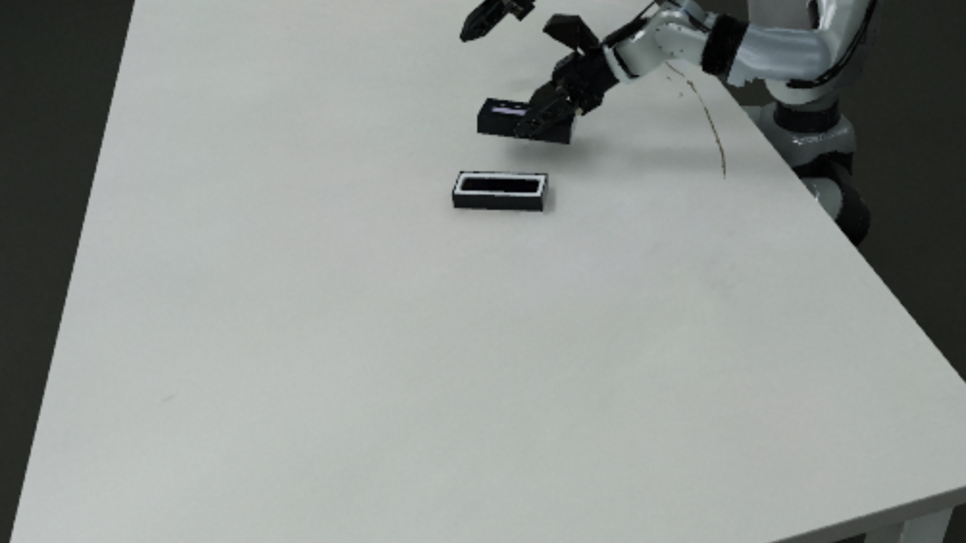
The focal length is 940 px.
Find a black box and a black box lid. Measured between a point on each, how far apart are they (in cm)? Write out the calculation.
Black box: at (478, 199), depth ≈ 105.9 cm
Black box lid: at (497, 114), depth ≈ 109.7 cm
Difference in the image plane ≈ 10.3 cm
Depth difference = 109.7 - 105.9 = 3.8 cm
Straight-line distance = √(difference in the image plane² + depth difference²) = √(10.3² + 3.8²) = 11.0 cm
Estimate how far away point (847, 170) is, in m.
1.340
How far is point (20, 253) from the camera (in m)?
2.297
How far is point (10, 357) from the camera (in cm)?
201.5
